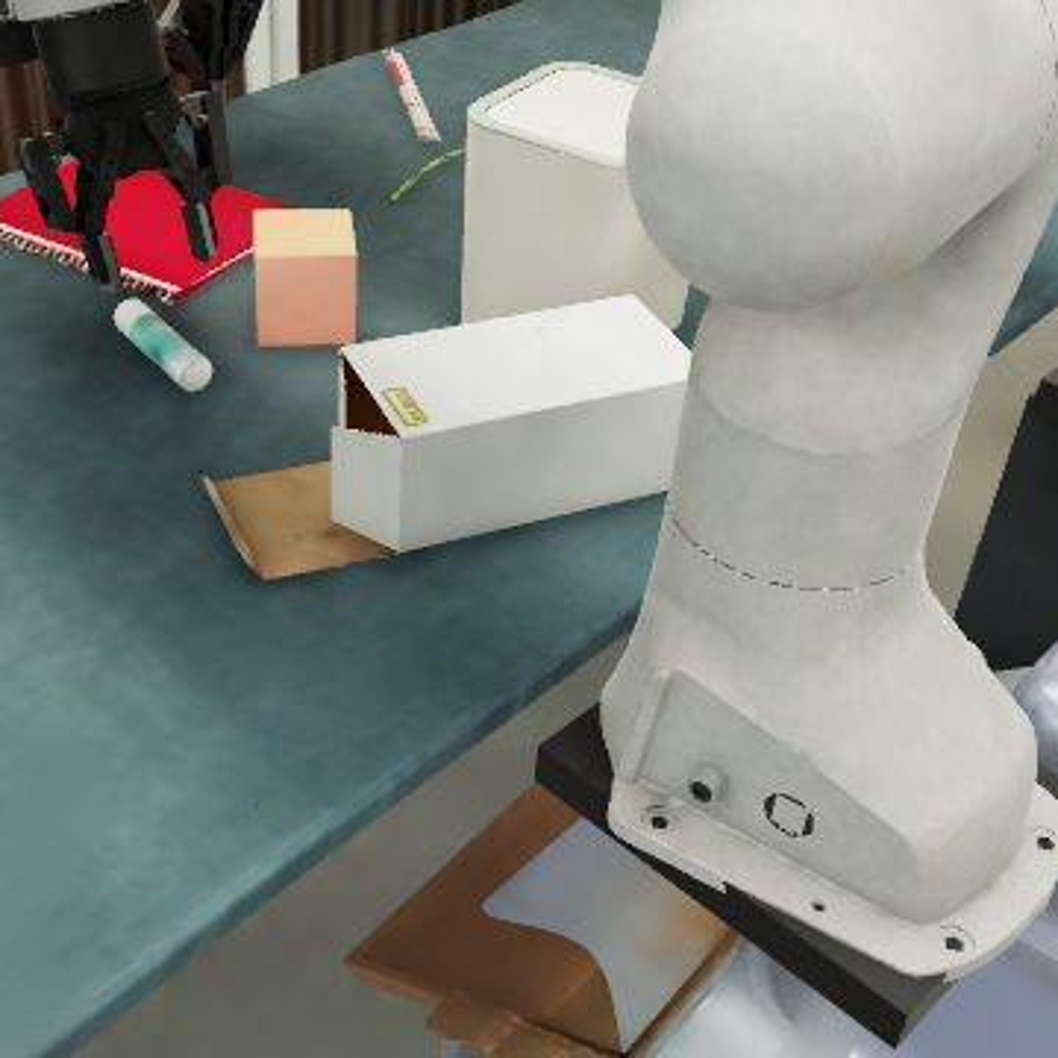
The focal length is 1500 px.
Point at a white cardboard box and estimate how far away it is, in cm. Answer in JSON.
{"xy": [433, 412], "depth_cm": 83.3}
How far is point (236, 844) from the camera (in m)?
0.690
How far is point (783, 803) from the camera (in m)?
0.646
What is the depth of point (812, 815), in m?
0.638
